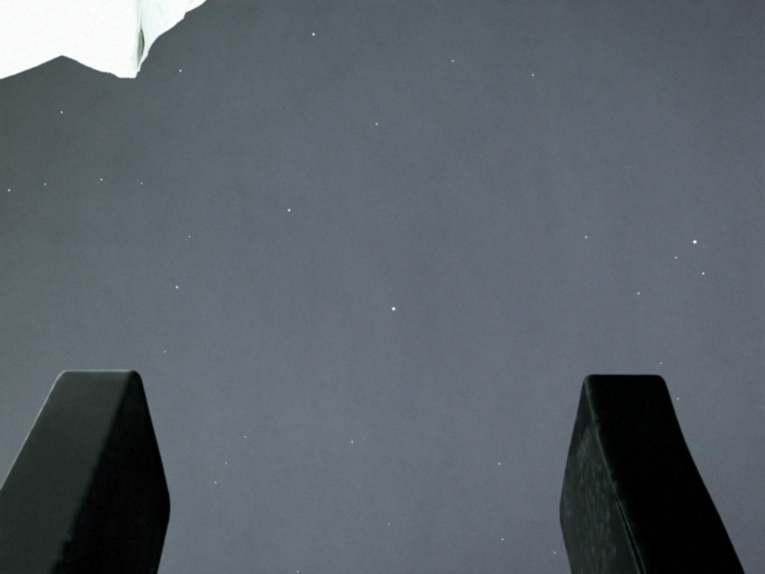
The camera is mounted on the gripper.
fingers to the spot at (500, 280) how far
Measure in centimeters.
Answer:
24.3 centimeters
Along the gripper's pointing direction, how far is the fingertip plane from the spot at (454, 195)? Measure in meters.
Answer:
0.219 meters
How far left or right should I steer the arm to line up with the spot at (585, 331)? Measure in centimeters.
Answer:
right: 8.3 centimeters
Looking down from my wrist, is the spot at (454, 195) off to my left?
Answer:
nope
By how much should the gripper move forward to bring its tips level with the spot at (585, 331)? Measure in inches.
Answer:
7.8 inches
